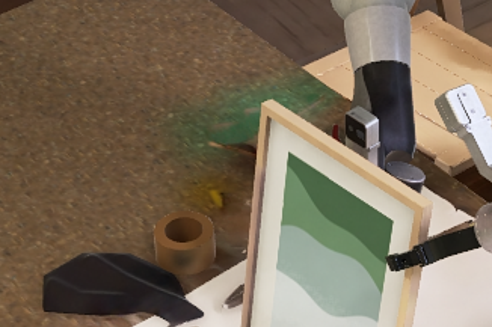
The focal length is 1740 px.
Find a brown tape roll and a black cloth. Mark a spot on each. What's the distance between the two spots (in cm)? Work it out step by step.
Brown tape roll: at (187, 231), depth: about 247.2 cm
Black cloth: at (85, 288), depth: about 241.3 cm
Difference in the image plane: about 16.2 cm
Depth difference = 247.2 - 241.3 = 5.9 cm
Straight-line distance = sqrt(difference in the image plane^2 + depth difference^2) = sqrt(16.2^2 + 5.9^2) = 17.2 cm
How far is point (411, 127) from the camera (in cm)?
239.7
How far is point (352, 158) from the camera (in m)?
2.006
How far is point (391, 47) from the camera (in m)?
2.410
